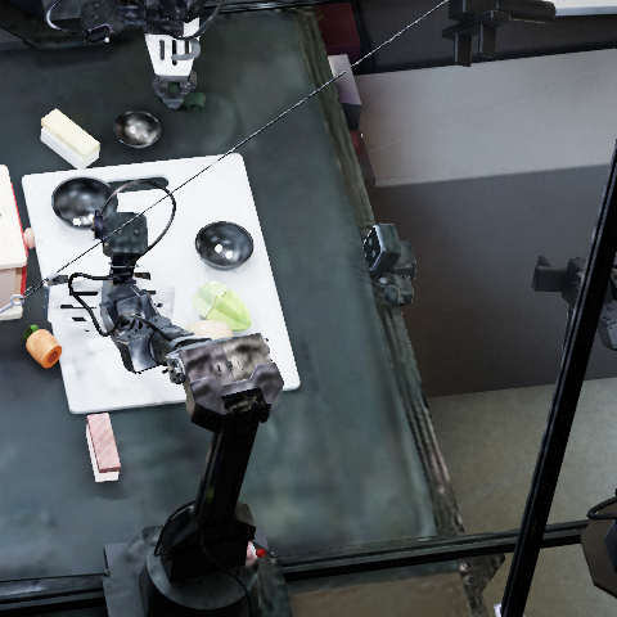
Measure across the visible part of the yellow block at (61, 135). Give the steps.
True span ≈ 8.0 cm
Opposite edges: (42, 119), (93, 160)
Span in the image = √((93 − 42)² + (160 − 119)²) = 65 px
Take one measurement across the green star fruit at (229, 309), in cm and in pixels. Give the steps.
True span ≈ 7.4 cm
Opposite edges: (196, 292), (251, 320)
Span in the image = √((251 − 196)² + (320 − 292)²) = 62 px
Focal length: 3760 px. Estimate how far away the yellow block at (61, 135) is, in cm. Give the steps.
Depth = focal length × true span ÷ span in the image = 3760 × 8.0 ÷ 65 = 462.8 cm
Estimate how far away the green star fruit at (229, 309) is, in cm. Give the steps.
Depth = focal length × true span ÷ span in the image = 3760 × 7.4 ÷ 62 = 448.8 cm
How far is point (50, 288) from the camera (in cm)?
422.9
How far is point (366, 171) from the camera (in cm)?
491.2
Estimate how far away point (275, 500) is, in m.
4.325
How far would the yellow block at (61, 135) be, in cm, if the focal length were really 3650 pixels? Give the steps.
Depth = focal length × true span ÷ span in the image = 3650 × 8.0 ÷ 65 = 449.2 cm
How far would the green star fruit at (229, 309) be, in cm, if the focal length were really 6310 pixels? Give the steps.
Depth = focal length × true span ÷ span in the image = 6310 × 7.4 ÷ 62 = 753.1 cm
